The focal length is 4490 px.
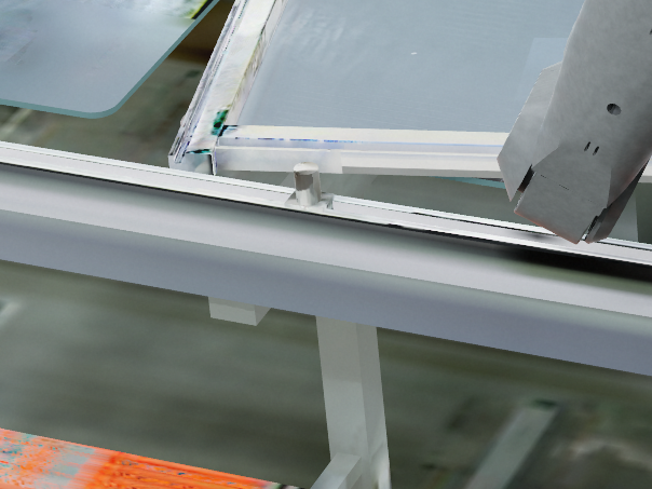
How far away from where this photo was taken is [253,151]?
12.630 ft

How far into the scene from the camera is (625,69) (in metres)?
3.25

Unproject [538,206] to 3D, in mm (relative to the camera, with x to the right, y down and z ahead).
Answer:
(161, -29, 3408)

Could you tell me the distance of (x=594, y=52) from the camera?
326.7 cm

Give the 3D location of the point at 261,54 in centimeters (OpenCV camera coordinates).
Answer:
(-5.7, -17.0, 401.5)

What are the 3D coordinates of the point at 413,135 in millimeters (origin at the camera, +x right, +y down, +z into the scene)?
(75, -93, 3839)

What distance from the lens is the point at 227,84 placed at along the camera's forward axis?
3941 millimetres

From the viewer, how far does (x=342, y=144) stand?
3.84m

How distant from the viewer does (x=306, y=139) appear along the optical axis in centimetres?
385.0

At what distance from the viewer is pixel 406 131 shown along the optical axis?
384.7cm

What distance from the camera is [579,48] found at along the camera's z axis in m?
3.28

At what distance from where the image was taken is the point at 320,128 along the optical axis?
3.86 m
